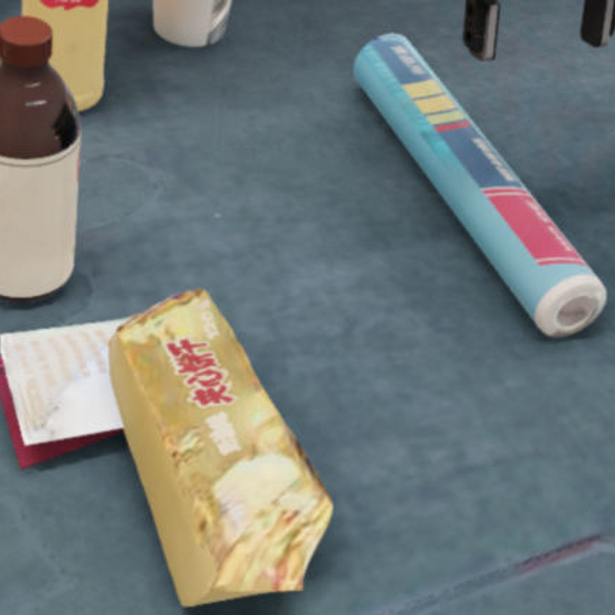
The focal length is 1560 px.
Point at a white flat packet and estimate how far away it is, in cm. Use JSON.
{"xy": [39, 409], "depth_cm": 88.8}
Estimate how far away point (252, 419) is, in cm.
86.6
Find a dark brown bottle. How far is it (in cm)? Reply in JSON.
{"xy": [39, 259], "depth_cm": 95.9}
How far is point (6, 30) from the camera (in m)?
0.88
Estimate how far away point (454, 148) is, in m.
1.08
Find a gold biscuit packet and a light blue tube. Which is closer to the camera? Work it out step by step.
Gold biscuit packet: at (188, 383), depth ≈ 87.4 cm
Light blue tube: at (489, 180), depth ≈ 105.6 cm
Depths: 87.4 < 105.6
Closer to the camera: gold biscuit packet
